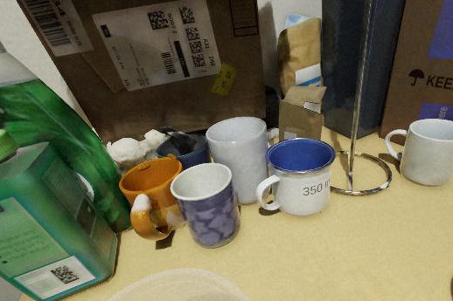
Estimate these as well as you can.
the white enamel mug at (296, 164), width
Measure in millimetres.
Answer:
89 mm
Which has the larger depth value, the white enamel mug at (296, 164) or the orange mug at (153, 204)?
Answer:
The white enamel mug
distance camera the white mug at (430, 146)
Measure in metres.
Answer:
0.331 m
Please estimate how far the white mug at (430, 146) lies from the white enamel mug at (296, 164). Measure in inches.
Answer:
7.6 in
